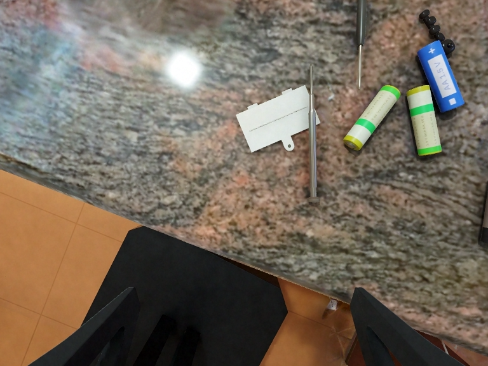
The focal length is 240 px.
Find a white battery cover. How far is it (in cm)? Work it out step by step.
Pixel: (293, 117)
Edges: (246, 138), (308, 111)
Span in pixels = √((308 - 246)² + (138 - 111)²) = 68 px
Actual span ≈ 5.2 cm
Distance = focal length × actual span / span in pixels = 240 × 5.2 / 68 = 18.4 cm
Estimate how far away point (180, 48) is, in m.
0.188
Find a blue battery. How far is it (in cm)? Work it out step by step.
Pixel: (434, 54)
Edges: (427, 44), (453, 108)
Span in pixels = √((453 - 427)² + (108 - 44)²) = 69 px
Actual span ≈ 4.9 cm
Distance = focal length × actual span / span in pixels = 240 × 4.9 / 69 = 17.0 cm
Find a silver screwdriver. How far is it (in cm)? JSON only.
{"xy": [312, 120], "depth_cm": 18.2}
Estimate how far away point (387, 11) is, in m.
0.186
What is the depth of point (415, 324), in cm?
19.8
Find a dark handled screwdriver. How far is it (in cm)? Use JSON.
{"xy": [361, 23], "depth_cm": 18.0}
